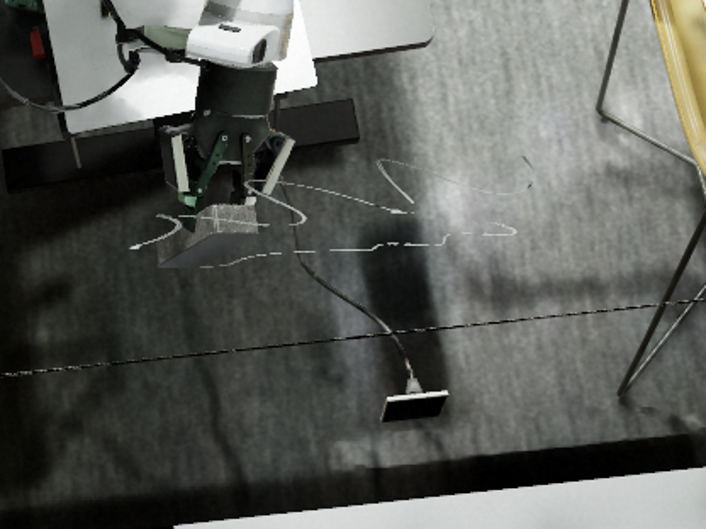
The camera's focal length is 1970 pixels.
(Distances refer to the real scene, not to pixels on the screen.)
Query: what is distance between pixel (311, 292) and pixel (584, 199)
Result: distance from pixel (311, 292) to pixel (584, 199) is roughly 48 cm
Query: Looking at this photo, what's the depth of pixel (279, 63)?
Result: Measured from the camera, pixel (279, 63) is 232 cm away.
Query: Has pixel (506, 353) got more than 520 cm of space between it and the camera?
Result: no
